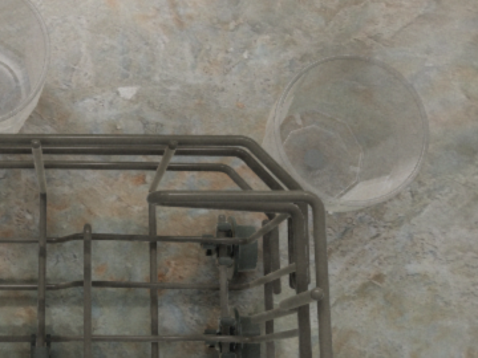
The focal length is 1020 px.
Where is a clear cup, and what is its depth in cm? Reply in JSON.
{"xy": [359, 131], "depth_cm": 61.8}
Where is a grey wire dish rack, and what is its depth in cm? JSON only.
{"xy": [233, 252], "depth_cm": 59.1}
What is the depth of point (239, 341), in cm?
55.8
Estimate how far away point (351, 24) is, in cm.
65.1
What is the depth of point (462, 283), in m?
0.62
